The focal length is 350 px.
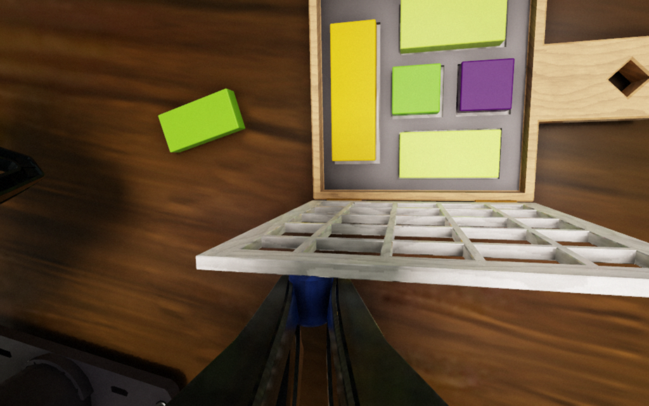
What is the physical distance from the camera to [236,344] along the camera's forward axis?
0.064m

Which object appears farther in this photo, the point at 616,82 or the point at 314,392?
the point at 314,392

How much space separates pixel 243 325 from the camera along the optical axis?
26.6 cm

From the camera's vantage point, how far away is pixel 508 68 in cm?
19.0

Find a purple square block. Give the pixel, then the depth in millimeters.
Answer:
(479, 90), 194 millimeters

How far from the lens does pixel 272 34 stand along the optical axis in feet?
0.756

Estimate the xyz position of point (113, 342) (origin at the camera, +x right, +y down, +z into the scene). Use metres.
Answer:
(-0.179, 0.118, 0.295)

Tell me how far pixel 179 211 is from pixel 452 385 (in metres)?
0.233

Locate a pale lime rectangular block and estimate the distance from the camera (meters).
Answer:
(461, 144), 0.201 meters

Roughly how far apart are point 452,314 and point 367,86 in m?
0.158

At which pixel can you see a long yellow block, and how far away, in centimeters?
(355, 104), 21.1 centimeters

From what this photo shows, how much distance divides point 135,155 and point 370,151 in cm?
18.0

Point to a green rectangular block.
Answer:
(205,122)

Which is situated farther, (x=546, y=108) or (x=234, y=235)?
(x=234, y=235)

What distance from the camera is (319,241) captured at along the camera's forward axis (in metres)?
0.115

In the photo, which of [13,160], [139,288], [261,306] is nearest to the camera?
[261,306]

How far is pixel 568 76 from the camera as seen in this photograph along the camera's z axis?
0.182 meters

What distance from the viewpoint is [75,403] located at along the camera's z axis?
260 mm

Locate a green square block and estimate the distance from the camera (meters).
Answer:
(425, 83), 0.200 meters

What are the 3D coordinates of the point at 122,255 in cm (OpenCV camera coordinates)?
(-16.3, 4.2, 28.0)

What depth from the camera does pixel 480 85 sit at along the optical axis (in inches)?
7.64

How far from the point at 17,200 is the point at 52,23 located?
0.148m
